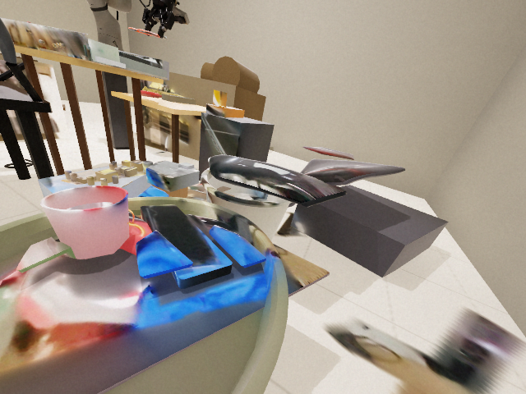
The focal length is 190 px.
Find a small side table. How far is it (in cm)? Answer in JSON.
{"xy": [152, 103], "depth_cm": 75.0}
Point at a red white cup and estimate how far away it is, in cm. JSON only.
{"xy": [94, 213], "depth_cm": 27.4}
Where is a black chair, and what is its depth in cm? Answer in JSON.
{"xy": [33, 139], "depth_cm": 53.3}
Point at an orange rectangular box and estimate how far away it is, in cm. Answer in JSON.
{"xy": [218, 103], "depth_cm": 79.4}
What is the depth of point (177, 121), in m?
0.776
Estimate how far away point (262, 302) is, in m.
0.297
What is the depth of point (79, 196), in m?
0.324
